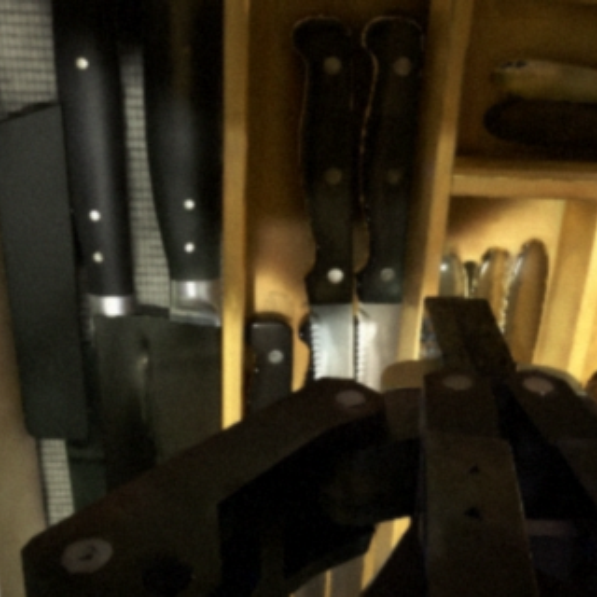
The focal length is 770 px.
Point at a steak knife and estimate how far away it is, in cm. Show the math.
Location: (387, 116)
Opposite edges: (362, 203), (410, 204)
Size in pixels = √((410 - 362)² + (204 - 203)²) = 48 px
Actual size ≈ 1.8 cm
Depth = focal length × actual size / size in pixels = 770 × 1.8 / 48 = 28.9 cm
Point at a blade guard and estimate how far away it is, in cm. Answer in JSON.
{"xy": [64, 403], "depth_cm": 32.3}
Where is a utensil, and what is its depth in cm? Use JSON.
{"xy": [568, 124], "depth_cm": 27.8}
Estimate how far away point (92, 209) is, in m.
0.288
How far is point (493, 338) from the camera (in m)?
0.148
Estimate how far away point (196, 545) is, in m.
0.089
